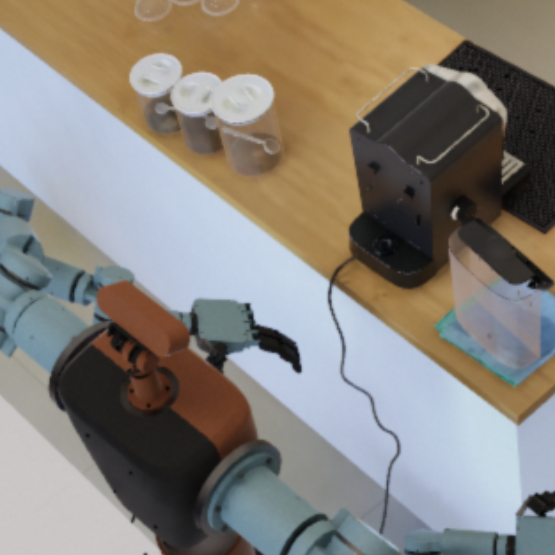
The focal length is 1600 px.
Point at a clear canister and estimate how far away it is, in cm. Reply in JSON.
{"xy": [261, 140], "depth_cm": 311.8}
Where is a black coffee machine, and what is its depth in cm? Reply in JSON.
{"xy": [444, 178], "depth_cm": 277.3}
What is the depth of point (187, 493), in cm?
235.7
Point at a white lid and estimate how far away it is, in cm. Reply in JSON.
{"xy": [250, 94], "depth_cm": 309.4}
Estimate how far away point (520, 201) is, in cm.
302.1
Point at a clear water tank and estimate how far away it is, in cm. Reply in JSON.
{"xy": [500, 284], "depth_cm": 279.2}
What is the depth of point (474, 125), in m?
2.786
